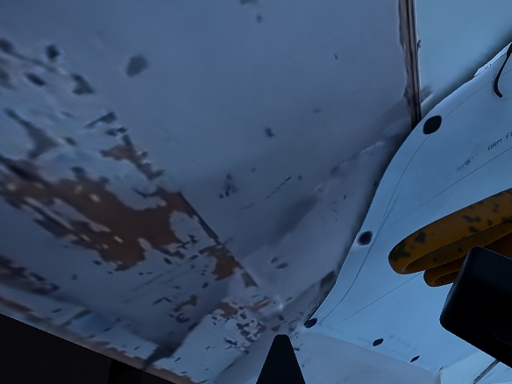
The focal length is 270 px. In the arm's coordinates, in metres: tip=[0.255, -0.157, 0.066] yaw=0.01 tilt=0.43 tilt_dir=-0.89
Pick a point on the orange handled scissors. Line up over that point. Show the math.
Orange handled scissors: at (508, 231)
Where the gripper would land: (242, 189)
Error right in the image: about 0.143 m
Error up in the image: about -0.008 m
Image right, in the arm's axes = (cos(yaw), sin(yaw)) = (cos(0.01), sin(0.01)) = (1.000, 0.010)
Image up, in the arm's axes = (-sin(yaw), cos(yaw)) = (-0.010, 1.000)
Move = error right * image right + error up * image up = 0.143 * (1.000, 0.010) + (-0.008) * (-0.010, 1.000) = (0.143, -0.007) m
New position = tip + move = (0.255, -0.157) + (0.143, -0.007) = (0.398, -0.164) m
Length of the move = sqrt(0.143^2 + (-0.007)^2) = 0.143 m
Already lined up (within 0.02 m)? 0.143 >= 0.02, so no
